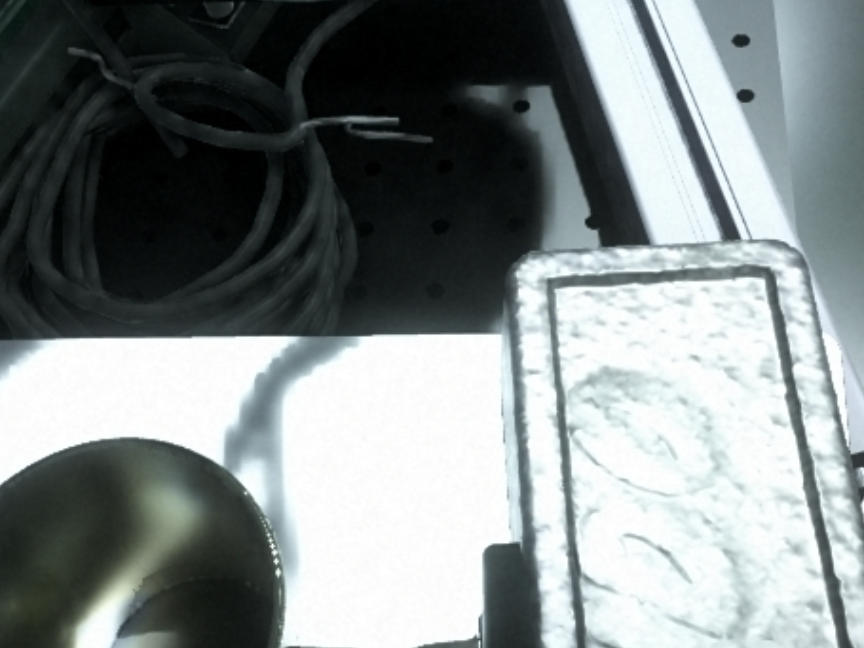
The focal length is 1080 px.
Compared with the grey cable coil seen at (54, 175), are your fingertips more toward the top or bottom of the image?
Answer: Bottom.
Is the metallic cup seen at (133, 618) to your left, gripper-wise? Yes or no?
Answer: Yes.
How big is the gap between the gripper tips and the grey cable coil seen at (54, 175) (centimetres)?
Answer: 27.6
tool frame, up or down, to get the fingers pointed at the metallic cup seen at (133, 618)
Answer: down
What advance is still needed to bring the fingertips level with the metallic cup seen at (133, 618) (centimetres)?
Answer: 7.6
